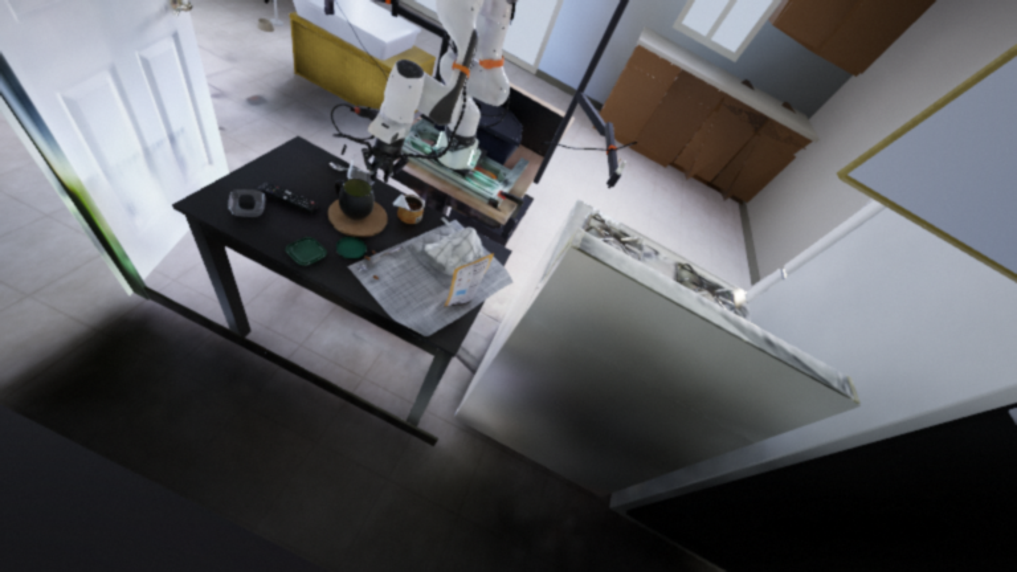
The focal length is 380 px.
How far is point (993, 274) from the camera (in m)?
0.800
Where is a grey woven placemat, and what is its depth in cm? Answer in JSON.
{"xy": [421, 301], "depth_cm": 114.8}
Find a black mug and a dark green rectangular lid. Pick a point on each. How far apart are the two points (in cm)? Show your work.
Black mug: at (360, 199), depth ≈ 116.4 cm
Dark green rectangular lid: at (299, 253), depth ≈ 110.3 cm
Offset in the image plane ≈ 23.1 cm
Depth offset = 116.4 - 110.3 = 6.1 cm
Distance = √(offset in the image plane² + depth offset²) = √(23.1² + 6.1²) = 23.9 cm
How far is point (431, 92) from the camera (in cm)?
102.3
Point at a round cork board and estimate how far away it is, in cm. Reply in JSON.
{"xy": [339, 221], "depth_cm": 121.4}
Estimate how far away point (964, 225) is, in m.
0.471
